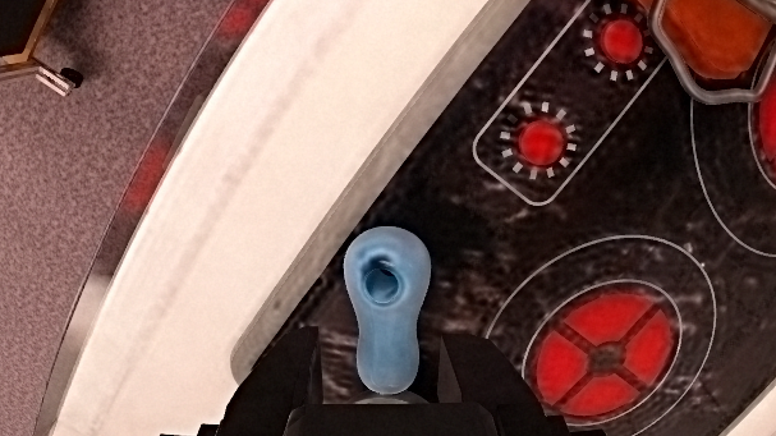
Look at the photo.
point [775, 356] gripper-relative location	right: 16.3 cm, down: 2.2 cm and forward: 2.0 cm
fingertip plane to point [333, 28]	2.1 cm
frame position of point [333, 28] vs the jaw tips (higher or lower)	higher
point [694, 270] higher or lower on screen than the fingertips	higher
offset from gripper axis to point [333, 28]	left: 1.3 cm and up: 8.6 cm
